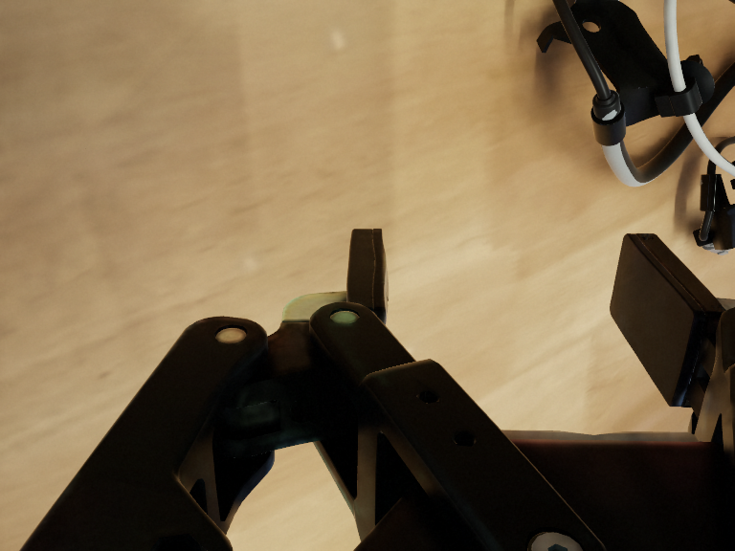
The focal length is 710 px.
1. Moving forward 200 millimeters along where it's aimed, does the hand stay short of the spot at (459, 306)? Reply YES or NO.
NO.
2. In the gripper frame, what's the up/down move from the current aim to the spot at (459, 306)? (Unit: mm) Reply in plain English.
For the arm to point straight at the spot at (459, 306), its up/down shift in the gripper's own frame is 74 millimeters down.
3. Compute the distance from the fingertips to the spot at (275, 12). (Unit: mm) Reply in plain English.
The separation between the fingertips and the spot at (275, 12) measures 95 millimeters.
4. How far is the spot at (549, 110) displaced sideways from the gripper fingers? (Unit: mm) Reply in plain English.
Laterally, the spot at (549, 110) lies away from the gripper tips by 43 millimeters to the right.
